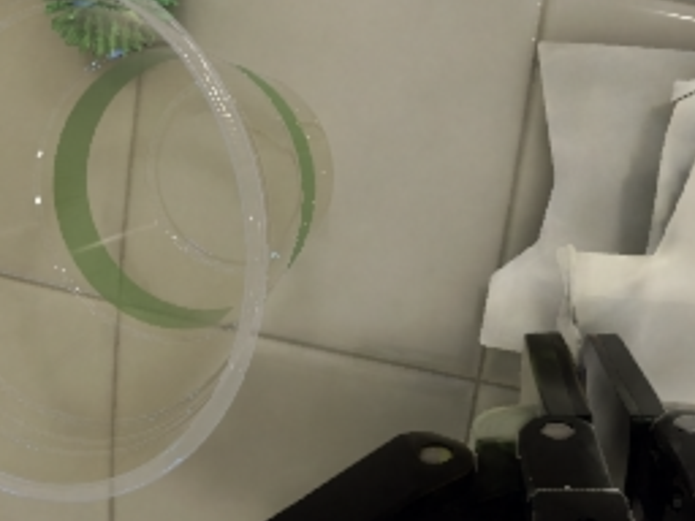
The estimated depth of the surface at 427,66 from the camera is 22.1cm.
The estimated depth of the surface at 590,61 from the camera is 20.5cm.
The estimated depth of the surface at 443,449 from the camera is 11.8cm.
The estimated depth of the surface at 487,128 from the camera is 22.0cm.
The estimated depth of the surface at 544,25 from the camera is 21.2cm.
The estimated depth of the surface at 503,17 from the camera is 21.4cm.
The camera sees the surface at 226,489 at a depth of 26.1cm.
